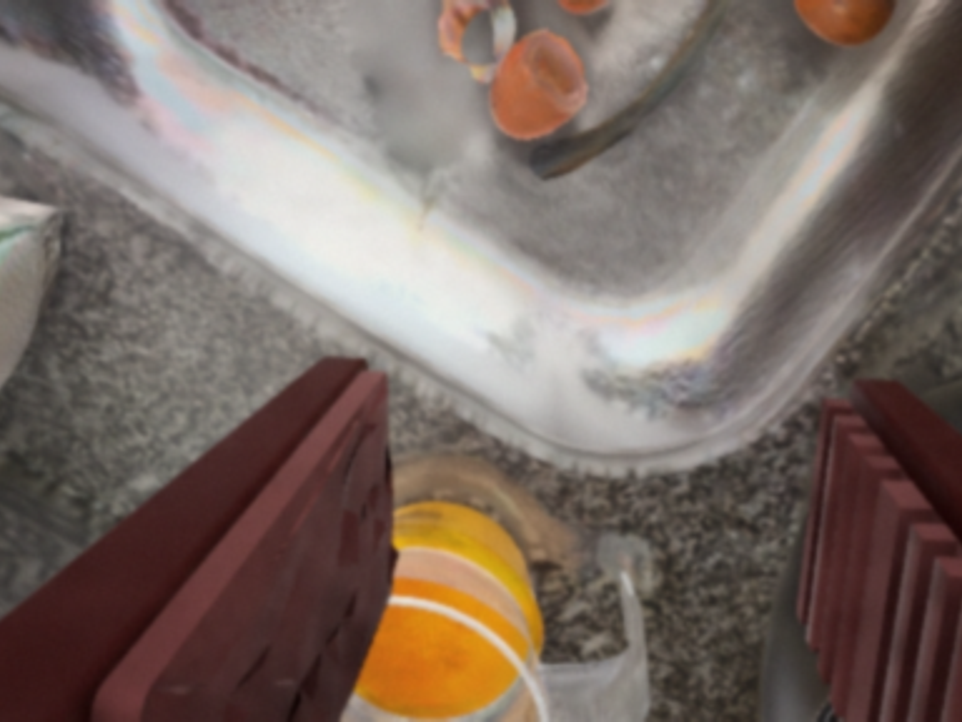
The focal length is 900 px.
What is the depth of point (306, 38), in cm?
45.5
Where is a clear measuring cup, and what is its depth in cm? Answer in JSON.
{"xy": [574, 695], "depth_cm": 29.2}
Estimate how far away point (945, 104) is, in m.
0.36
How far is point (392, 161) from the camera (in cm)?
47.0
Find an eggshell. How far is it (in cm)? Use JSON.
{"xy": [547, 99], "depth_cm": 41.9}
